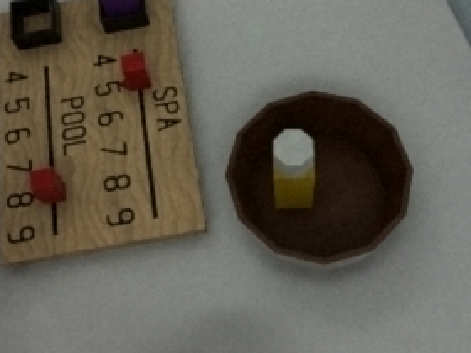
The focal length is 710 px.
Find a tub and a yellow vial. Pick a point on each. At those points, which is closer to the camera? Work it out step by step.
Tub: pixel (350, 195), depth ≈ 39.4 cm
Yellow vial: pixel (291, 177), depth ≈ 35.1 cm
Depths: 35.1 < 39.4
Closer: yellow vial
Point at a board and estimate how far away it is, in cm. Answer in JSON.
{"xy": [125, 143], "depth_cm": 42.2}
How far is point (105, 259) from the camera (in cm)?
40.3
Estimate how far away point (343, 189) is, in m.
0.397
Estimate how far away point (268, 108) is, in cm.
38.4
